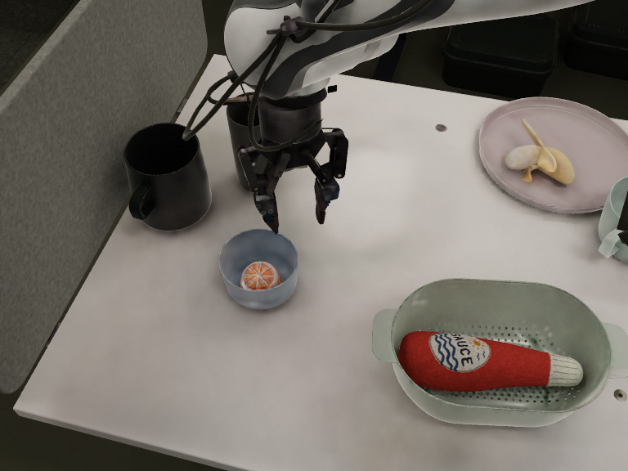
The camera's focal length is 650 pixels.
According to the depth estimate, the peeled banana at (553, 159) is 102.1 cm from the camera.
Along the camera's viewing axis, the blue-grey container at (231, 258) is 95.1 cm out.
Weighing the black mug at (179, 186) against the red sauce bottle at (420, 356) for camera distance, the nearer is the red sauce bottle.
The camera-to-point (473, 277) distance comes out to 96.0 cm.
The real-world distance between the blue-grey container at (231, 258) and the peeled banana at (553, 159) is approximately 52.5 cm.
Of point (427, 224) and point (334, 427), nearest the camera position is point (334, 427).
